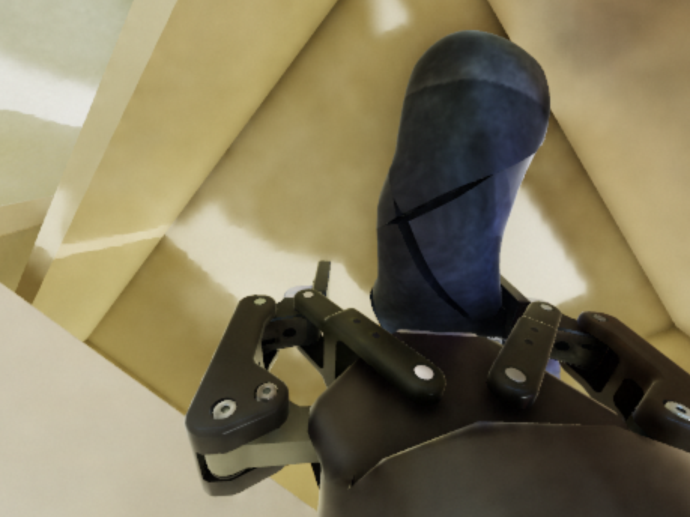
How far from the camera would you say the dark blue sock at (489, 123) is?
The dark blue sock at (489, 123) has a depth from the camera of 0.112 m.
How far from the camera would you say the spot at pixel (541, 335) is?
The spot at pixel (541, 335) has a depth from the camera of 0.088 m.
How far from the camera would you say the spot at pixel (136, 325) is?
The spot at pixel (136, 325) has a depth from the camera of 0.320 m.
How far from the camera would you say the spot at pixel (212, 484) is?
The spot at pixel (212, 484) has a depth from the camera of 0.067 m.
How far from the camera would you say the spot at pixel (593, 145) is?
The spot at pixel (593, 145) has a depth from the camera of 0.143 m.
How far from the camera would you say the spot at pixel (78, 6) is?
The spot at pixel (78, 6) has a depth from the camera of 0.194 m.
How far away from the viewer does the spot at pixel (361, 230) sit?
The distance between the lens and the spot at pixel (361, 230) is 0.214 m.
